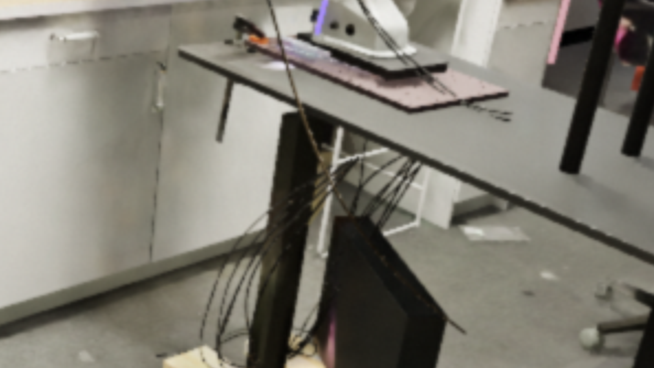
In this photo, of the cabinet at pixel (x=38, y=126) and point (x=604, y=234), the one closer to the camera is point (x=604, y=234).
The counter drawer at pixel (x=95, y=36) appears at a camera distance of 2.59 m.
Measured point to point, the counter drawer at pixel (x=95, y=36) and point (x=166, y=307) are 0.85 m apart.
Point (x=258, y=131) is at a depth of 3.22 m.
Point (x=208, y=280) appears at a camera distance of 3.25 m.
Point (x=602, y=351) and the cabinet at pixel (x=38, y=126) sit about 1.75 m from each other.
